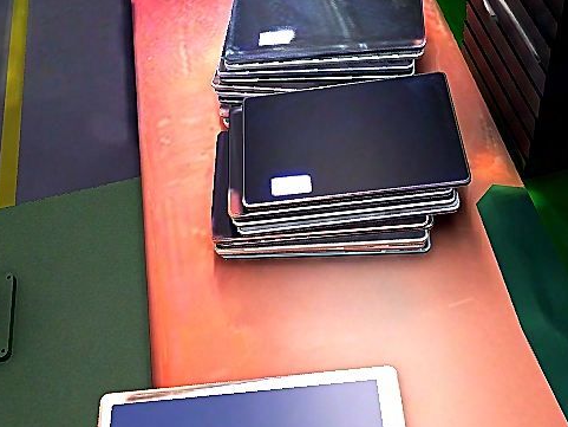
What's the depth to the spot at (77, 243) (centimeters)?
around 149.6 centimetres
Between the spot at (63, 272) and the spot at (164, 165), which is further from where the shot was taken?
the spot at (63, 272)
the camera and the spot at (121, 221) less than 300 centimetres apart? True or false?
true
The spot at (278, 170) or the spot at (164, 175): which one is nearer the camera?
the spot at (278, 170)
